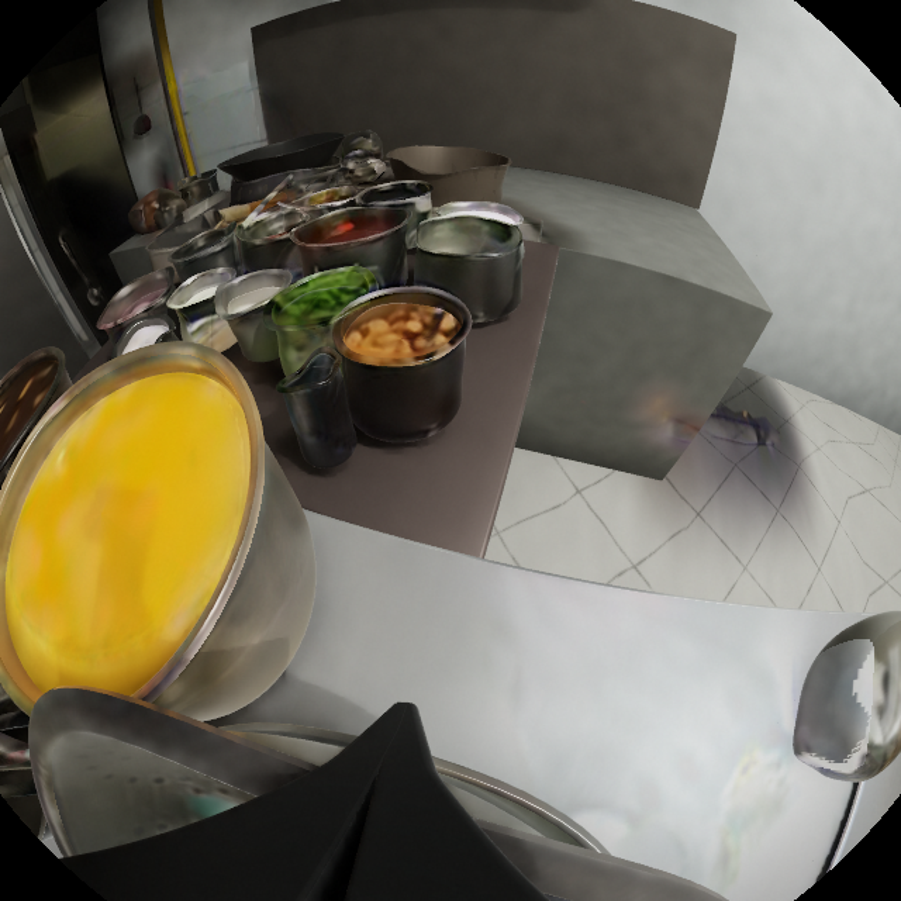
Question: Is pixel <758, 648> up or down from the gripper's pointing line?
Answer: down

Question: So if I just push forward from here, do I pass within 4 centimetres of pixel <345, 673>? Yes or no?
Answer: no

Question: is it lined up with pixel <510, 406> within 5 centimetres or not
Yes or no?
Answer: no

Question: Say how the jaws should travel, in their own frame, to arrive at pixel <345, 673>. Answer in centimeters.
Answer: left by 4.8 centimetres, down by 6.8 centimetres and forward by 11.1 centimetres

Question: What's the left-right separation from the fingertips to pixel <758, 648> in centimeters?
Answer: right by 21.5 centimetres

